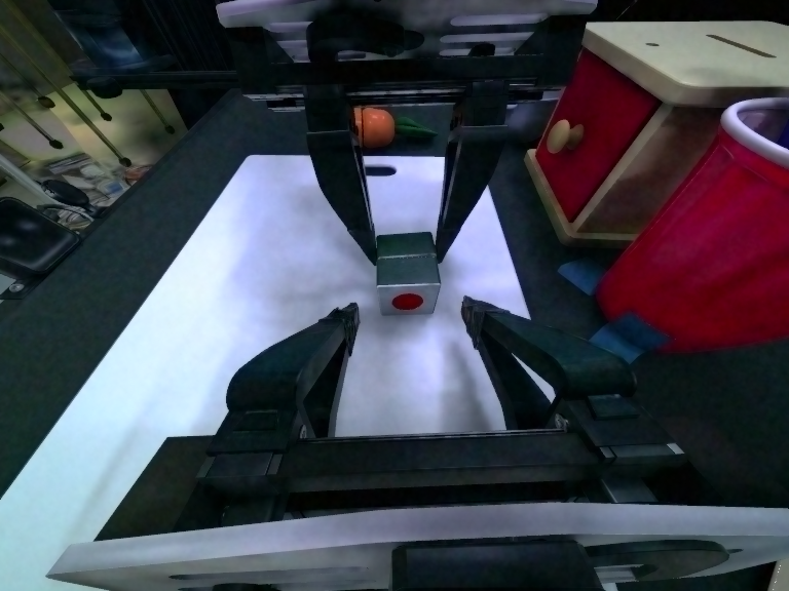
Is the orange toy carrot at 379,125 left or right of the gripper, and by how much (cm)? Answer in a sentence.

The left/right gap between the gripper fingers and the orange toy carrot at 379,125 measures 2.2 cm to the left.

how far till the fingertips are even with the orange toy carrot at 379,125
Answer in cm. Answer in a sentence.

The fingertips would draw even with the orange toy carrot at 379,125 after a forward move of 22.8 cm.

The spot at 622,111 — how far ahead of the fingertips along the approach axis (cm)? Answer in a sentence.

The axial distance from the jaws to the spot at 622,111 is 8.4 cm.

How far should I advance the hand so its fingertips are level with the spot at 437,96 (cm)? Answer in a sentence.

Only counting the approach direction, the spot at 437,96 is forward of the fingertip plane by 5.5 cm.

Do you need to move left to be aligned with the spot at 437,96? Return a boolean.

False

In this picture, how far from the camera is the spot at 414,61 (cm)? Answer in a sentence.

The spot at 414,61 appears at a camera distance of 10.5 cm.

Left or right: which way must the jaws travel to line up with the spot at 622,111? Answer in a sentence.

Horizontally, the spot at 622,111 is offset from the gripper to the right.

